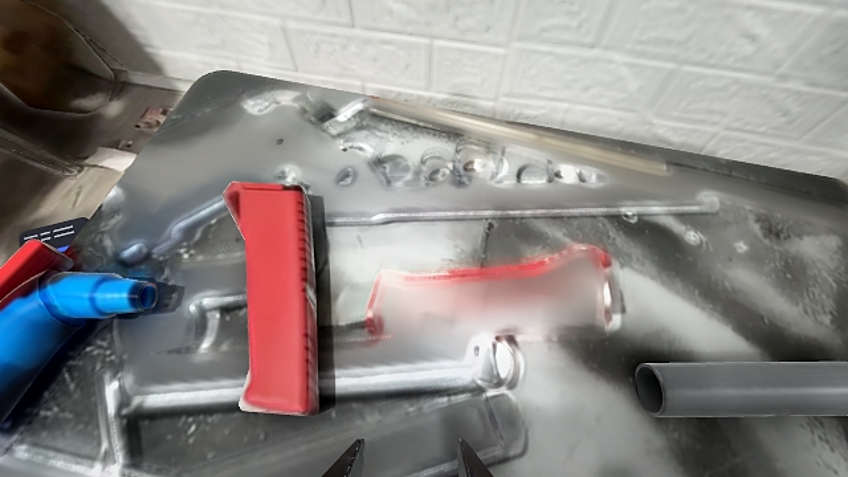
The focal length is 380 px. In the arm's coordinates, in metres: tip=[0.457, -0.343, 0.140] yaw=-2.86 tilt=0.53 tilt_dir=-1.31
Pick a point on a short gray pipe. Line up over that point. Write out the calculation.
Short gray pipe: at (770, 399)
Where the gripper would land: (413, 441)
Error right in the image ≈ 0.144 m
Error up in the image ≈ 0.016 m
Image right, in the arm's axes = (cos(yaw), sin(yaw)) = (cos(-2.86), sin(-2.86)) = (-0.961, -0.278)
Image up, in the arm's axes = (-sin(yaw), cos(yaw)) = (0.278, -0.961)
Move = error right × image right + error up × image up = 0.144 × (-0.961, -0.278) + 0.016 × (0.278, -0.961) = (-0.134, -0.055) m
Goal = tip + move = (0.457, -0.343) + (-0.134, -0.055) = (0.323, -0.398) m
Length of the move = √((-0.134)² + (-0.055)²) = 0.145 m
Lined up already (within 0.02 m)? 0.145 ≥ 0.02, so no
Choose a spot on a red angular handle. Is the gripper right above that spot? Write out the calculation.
Red angular handle: at (270, 325)
Where the gripper would land: (413, 441)
Error right in the image ≈ -0.064 m
Error up in the image ≈ 0.047 m
Image right, in the arm's axes = (cos(yaw), sin(yaw)) = (cos(-2.86), sin(-2.86)) = (-0.961, -0.278)
Image up, in the arm's axes = (-sin(yaw), cos(yaw)) = (0.278, -0.961)
Move = error right × image right + error up × image up = -0.064 × (-0.961, -0.278) + 0.047 × (0.278, -0.961) = (0.075, -0.027) m
Goal = tip + move = (0.457, -0.343) + (0.075, -0.027) = (0.532, -0.370) m
Length of the move = √(0.075² + (-0.027)²) = 0.080 m
Lined up (within 0.02 m)? 0.080 ≥ 0.02, so no
